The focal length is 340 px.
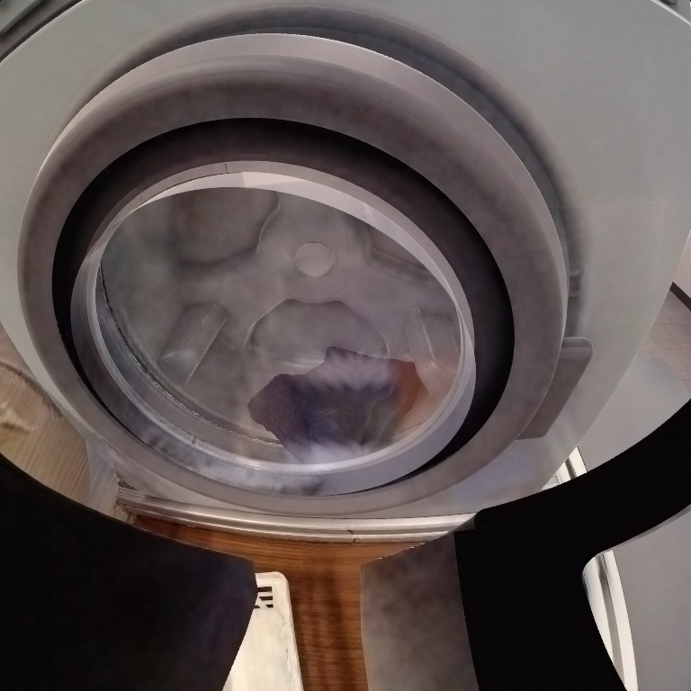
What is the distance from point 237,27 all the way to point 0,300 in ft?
0.629

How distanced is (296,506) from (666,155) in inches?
10.30

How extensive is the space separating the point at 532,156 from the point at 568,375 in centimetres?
8.1

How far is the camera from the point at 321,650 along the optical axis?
194mm

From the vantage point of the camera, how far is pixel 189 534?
10.81 inches

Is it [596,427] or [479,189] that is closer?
[479,189]

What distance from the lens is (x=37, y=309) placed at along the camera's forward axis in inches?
3.89

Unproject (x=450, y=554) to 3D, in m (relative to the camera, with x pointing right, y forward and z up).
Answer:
(0.005, 0.014, -0.011)

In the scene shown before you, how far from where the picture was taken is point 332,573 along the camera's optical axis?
0.250 metres

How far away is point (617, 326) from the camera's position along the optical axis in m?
0.119

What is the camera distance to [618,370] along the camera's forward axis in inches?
5.37

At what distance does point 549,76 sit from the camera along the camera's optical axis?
63 mm

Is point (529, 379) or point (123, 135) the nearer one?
point (123, 135)

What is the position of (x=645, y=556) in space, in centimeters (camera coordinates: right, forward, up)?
(44.6, 28.4, -31.4)

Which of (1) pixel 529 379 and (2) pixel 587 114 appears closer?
(2) pixel 587 114

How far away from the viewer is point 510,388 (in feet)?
0.399

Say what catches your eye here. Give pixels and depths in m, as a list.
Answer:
- washing machine door [413,297]: 0.114 m
